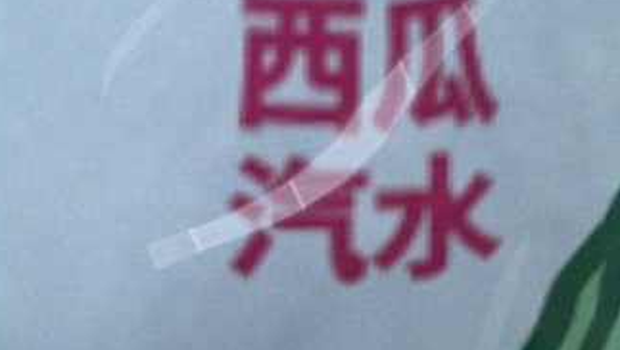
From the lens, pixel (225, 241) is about 8.5 centimetres away.
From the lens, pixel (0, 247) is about 9.2 centimetres away.
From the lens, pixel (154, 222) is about 8.5 centimetres away.
